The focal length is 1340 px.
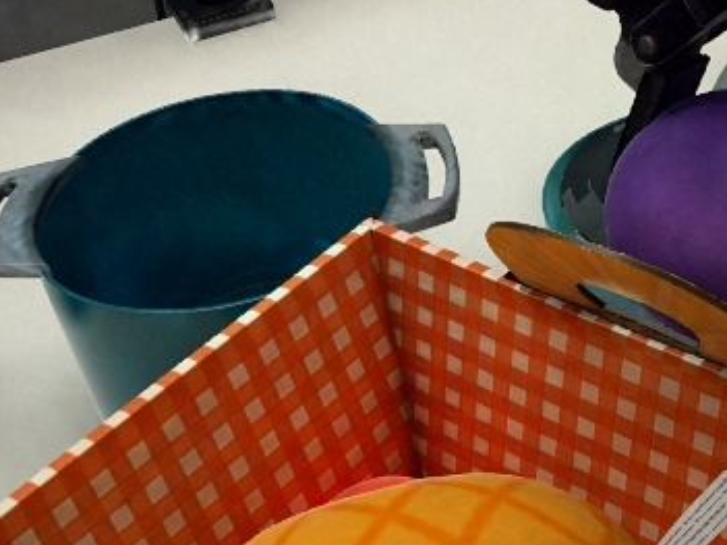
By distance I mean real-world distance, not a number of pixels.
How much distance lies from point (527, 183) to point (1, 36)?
2.427ft

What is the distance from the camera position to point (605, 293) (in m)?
0.45

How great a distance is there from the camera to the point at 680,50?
34.5 cm

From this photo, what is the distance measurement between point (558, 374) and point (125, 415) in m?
0.10

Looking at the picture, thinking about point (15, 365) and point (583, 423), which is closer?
point (583, 423)

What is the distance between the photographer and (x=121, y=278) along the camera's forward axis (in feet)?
1.54

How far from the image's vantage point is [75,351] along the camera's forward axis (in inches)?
16.21

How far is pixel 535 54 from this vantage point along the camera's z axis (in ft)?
1.99

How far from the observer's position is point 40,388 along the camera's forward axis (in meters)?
0.48

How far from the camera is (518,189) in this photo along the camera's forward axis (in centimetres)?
52.9

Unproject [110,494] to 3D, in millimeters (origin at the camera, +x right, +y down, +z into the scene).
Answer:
(-57, 51, 313)

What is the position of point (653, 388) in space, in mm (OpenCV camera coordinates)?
(68, 27, 311)

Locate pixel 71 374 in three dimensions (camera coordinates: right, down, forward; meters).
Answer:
(-0.102, 0.036, 0.482)

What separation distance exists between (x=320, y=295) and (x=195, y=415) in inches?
1.82

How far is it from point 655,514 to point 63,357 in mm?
244

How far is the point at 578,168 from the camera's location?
480mm

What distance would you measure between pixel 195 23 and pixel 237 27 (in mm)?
20

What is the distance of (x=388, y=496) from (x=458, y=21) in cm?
42.1

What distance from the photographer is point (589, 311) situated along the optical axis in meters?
0.32
